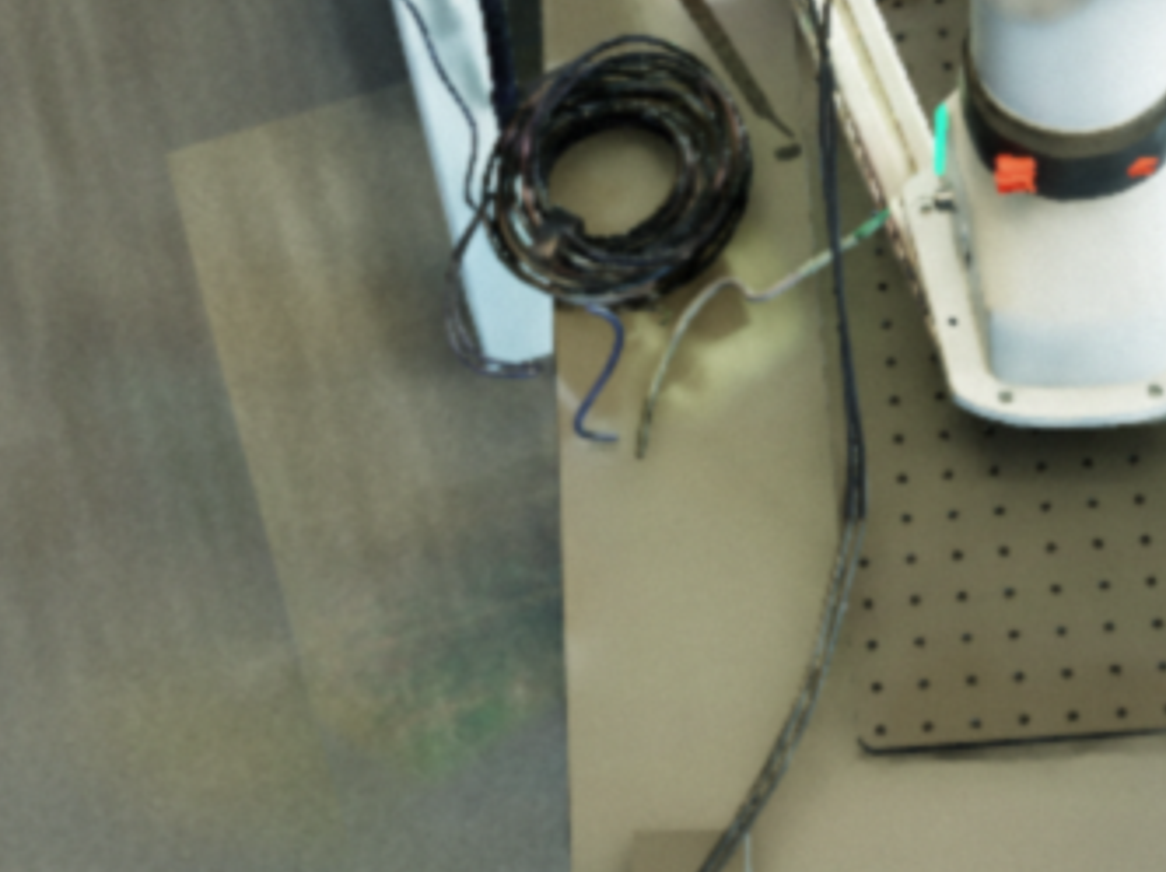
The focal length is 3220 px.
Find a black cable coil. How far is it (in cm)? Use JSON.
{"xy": [635, 267], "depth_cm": 188.0}
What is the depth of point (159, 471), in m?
2.76
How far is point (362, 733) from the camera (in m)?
2.61
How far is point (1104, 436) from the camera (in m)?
1.80
